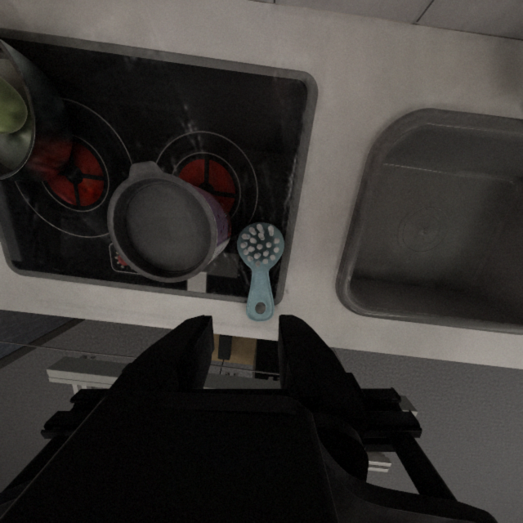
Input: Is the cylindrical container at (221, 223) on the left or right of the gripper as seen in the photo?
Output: left
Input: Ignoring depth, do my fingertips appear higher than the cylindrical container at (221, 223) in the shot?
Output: no
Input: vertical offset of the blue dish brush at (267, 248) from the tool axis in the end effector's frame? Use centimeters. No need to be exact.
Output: 3cm up
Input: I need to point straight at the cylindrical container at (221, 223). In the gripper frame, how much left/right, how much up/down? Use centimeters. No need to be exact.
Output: 2cm left / 5cm up
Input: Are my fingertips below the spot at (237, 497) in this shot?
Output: no
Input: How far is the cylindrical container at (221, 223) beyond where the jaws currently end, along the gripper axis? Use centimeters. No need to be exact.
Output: 4cm
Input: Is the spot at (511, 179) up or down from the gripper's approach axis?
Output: up
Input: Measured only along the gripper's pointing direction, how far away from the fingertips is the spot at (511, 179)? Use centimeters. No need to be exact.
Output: 14cm
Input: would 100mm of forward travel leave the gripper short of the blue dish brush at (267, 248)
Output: no
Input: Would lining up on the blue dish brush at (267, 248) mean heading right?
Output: yes
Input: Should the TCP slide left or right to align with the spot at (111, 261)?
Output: left
